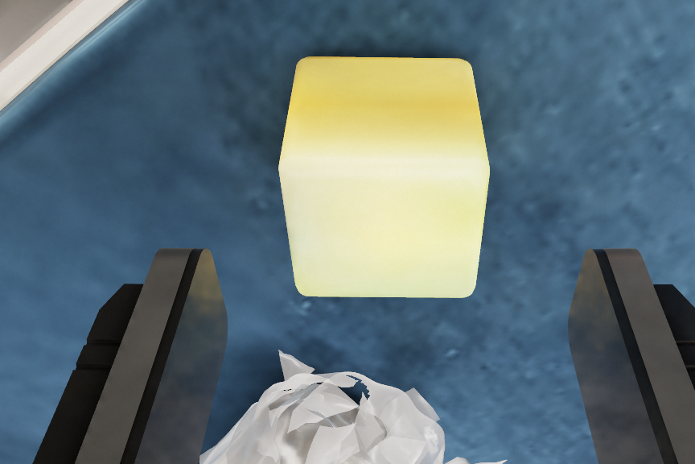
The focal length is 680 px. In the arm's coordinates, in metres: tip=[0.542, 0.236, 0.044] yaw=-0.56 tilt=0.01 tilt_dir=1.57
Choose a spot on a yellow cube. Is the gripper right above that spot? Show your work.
Yellow cube: pixel (365, 216)
Where the gripper would land: (398, 223)
Offset right in the picture ~ -0.006 m
Offset up in the picture ~ 0.002 m
Picture right, in the arm's axes = (cos(yaw), sin(yaw)) = (cos(-0.56), sin(-0.56)) = (0.847, -0.531)
Picture up, in the arm's axes = (-sin(yaw), cos(yaw)) = (0.531, 0.847)
Move = offset right * picture right + offset up * picture up = -0.006 * (0.847, -0.531) + 0.002 * (0.531, 0.847) = (-0.004, 0.005) m
Goal = tip + move = (0.542, 0.236) + (-0.004, 0.005) = (0.538, 0.241) m
Length of the move = sqrt((-0.004)**2 + 0.005**2) = 0.006 m
Lined up (within 0.02 m)? 0.006 < 0.02, so yes
